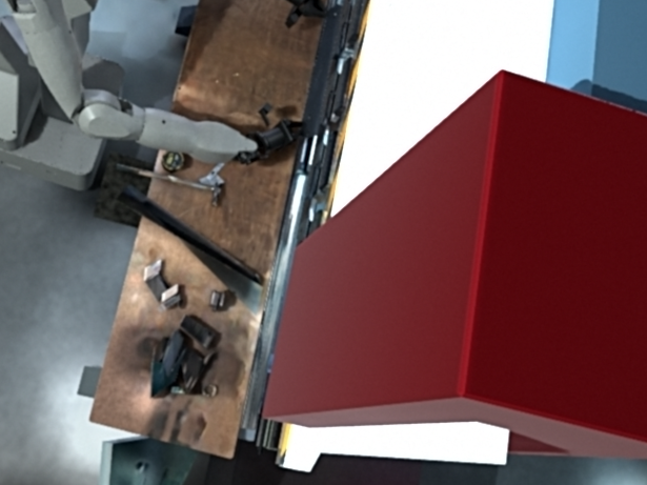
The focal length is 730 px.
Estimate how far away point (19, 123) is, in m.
2.661
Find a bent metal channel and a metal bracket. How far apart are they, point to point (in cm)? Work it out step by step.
Bent metal channel: at (219, 260), depth ≈ 209.5 cm
Metal bracket: at (158, 288), depth ≈ 203.9 cm
Difference in the image plane ≈ 18.5 cm
Depth difference = 209.5 - 203.9 = 5.6 cm
Straight-line distance = √(difference in the image plane² + depth difference²) = √(18.5² + 5.6²) = 19.3 cm
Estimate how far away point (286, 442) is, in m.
1.643
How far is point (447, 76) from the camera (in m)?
1.256
